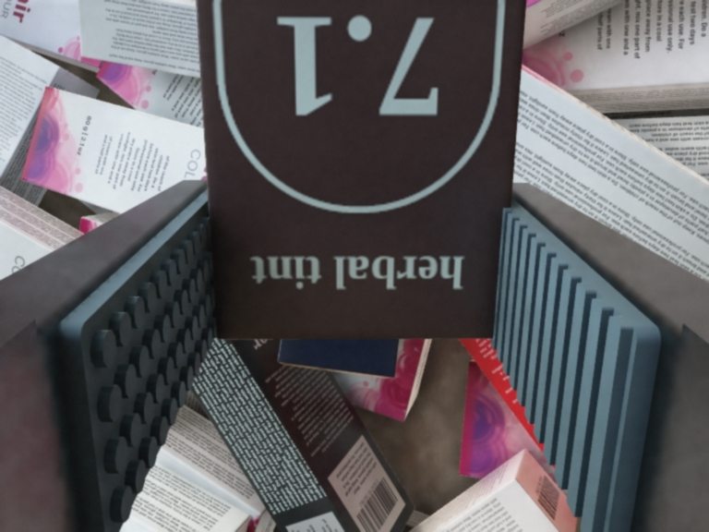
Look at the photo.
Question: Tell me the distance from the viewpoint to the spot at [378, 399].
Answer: 27.2cm

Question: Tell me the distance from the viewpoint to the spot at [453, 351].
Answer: 29.4cm

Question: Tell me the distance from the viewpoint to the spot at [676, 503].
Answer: 5.0cm

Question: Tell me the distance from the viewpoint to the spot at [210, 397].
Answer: 24.2cm

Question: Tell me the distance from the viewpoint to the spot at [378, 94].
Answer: 9.0cm

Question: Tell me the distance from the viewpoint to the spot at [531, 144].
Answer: 19.2cm

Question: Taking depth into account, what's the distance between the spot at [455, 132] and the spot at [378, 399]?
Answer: 19.5cm

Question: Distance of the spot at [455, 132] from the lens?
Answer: 9.2cm

